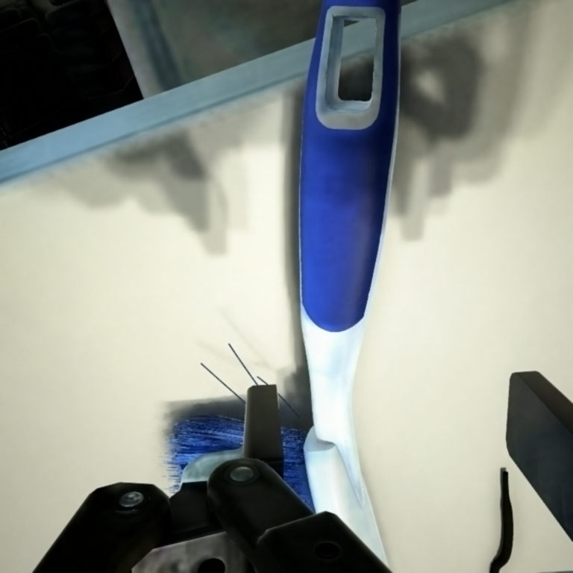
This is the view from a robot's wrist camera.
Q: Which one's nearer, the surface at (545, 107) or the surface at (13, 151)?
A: the surface at (545, 107)
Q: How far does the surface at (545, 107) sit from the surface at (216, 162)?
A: 10.3 cm
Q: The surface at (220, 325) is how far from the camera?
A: 23.8 cm
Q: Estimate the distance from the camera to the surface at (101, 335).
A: 23.6 cm
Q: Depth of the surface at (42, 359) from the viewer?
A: 23.8 cm
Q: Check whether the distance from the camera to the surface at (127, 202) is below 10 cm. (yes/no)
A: no
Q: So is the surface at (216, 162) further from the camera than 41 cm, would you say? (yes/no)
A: no
